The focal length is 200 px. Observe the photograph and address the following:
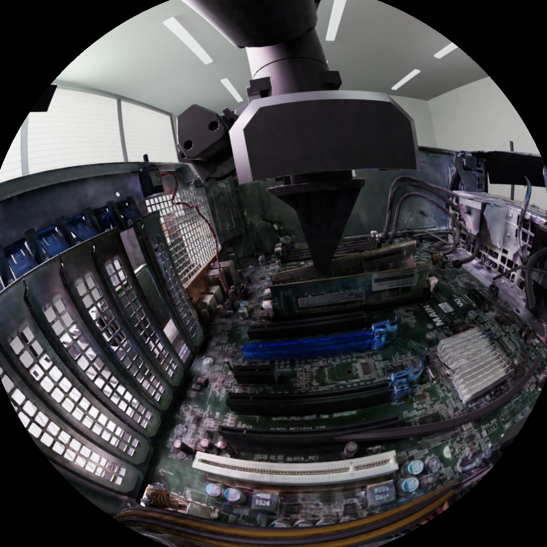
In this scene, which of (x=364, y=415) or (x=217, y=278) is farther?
(x=217, y=278)

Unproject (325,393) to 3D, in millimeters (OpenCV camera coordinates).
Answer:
(26, 61, 87)

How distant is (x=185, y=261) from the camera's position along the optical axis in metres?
0.185

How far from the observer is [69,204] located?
6.4cm

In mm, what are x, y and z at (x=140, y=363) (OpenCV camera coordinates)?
(-117, 79, 139)

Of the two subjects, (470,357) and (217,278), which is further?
(217,278)

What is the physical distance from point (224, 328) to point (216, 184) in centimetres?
18.7

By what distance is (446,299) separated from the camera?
0.435ft

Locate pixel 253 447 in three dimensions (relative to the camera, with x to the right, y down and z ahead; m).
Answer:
(-0.010, 0.087, 0.074)

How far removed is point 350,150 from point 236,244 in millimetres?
255

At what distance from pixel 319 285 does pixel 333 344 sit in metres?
0.046

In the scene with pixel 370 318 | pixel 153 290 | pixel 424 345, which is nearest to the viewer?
pixel 424 345

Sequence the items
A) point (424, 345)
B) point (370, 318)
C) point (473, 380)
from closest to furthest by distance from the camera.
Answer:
point (473, 380), point (424, 345), point (370, 318)

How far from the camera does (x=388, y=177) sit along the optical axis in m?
0.246

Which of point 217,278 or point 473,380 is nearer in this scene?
point 473,380

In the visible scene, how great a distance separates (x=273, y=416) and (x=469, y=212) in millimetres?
305

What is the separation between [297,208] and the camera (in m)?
0.123

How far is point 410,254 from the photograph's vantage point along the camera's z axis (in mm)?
149

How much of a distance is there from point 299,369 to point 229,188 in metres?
0.239

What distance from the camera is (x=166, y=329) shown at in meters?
0.209

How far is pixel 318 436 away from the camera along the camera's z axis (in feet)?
0.221

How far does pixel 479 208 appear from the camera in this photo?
0.124m

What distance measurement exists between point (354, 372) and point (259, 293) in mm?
133
